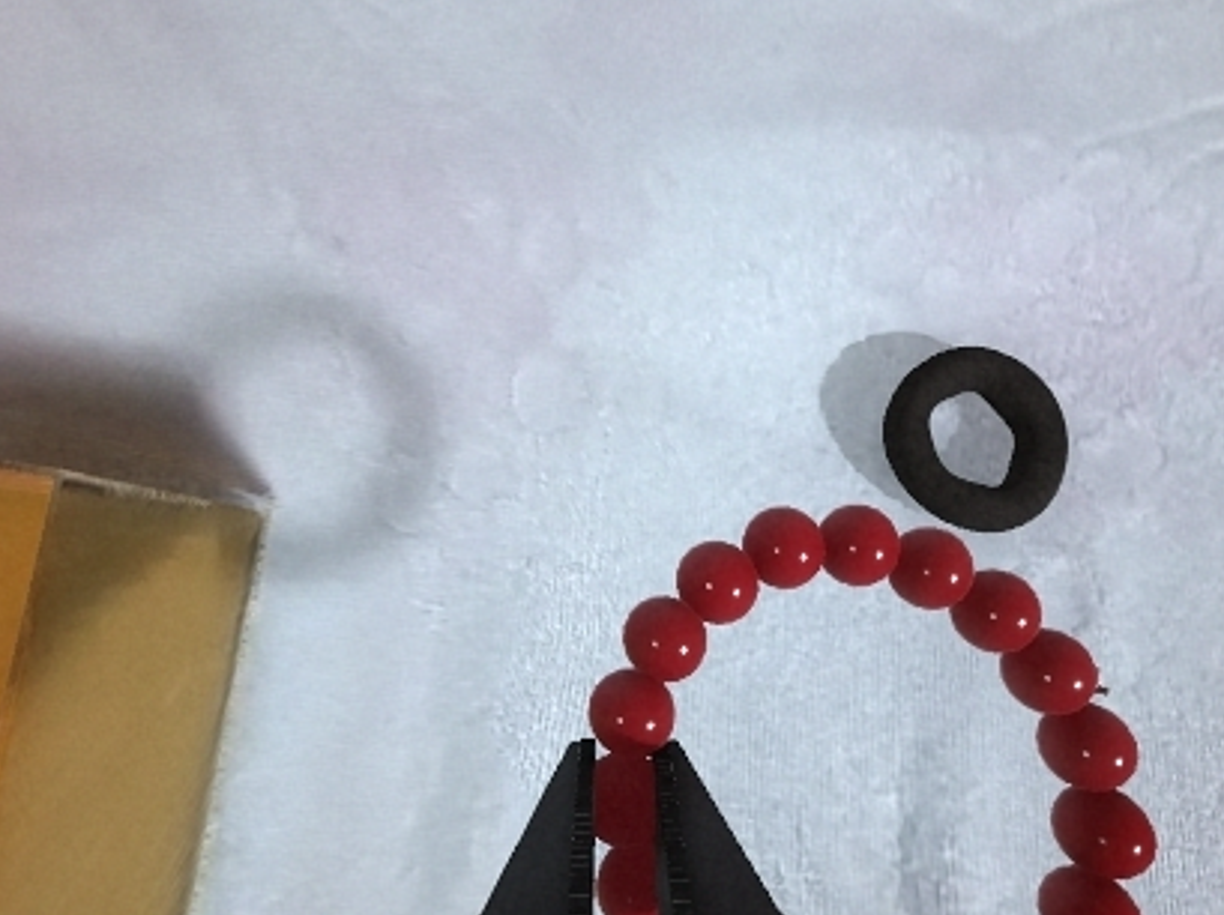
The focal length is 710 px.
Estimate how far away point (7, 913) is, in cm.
11.1
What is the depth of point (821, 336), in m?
0.200
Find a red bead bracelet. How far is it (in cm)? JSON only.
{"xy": [1111, 826], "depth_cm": 7.7}
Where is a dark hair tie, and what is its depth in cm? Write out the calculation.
Location: (911, 399)
Edges: (910, 371), (1047, 508)
Span in the image = sqrt((1047 - 910)^2 + (508 - 371)^2) = 194 px
Actual span ≈ 4.7 cm
Distance = focal length * actual span / span in the image = 710 * 4.7 / 194 = 17.2 cm
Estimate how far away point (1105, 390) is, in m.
0.193
